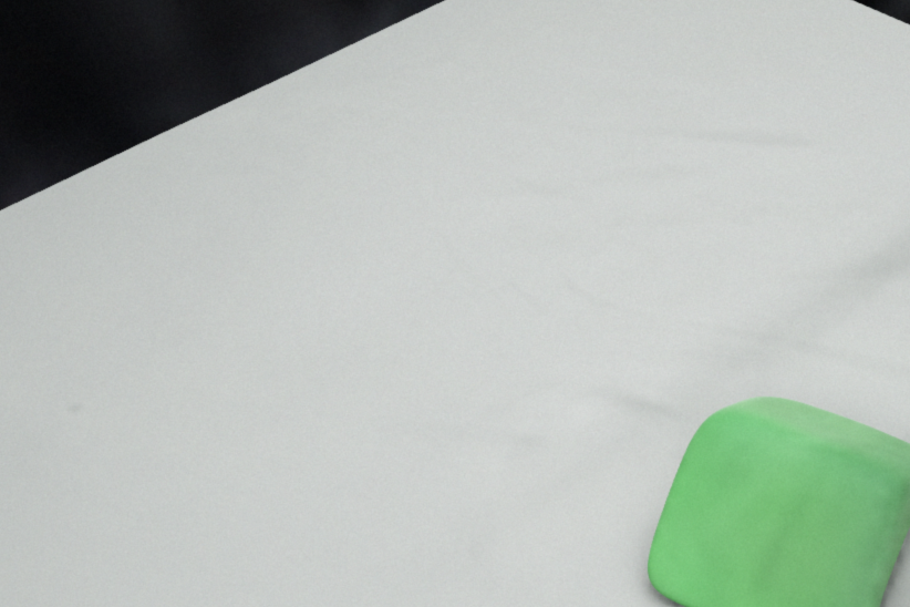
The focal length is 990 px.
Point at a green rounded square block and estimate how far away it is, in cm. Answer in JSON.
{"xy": [761, 513], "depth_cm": 33.5}
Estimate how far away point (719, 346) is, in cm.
43.7
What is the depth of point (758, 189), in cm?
50.1
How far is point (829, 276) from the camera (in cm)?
45.7
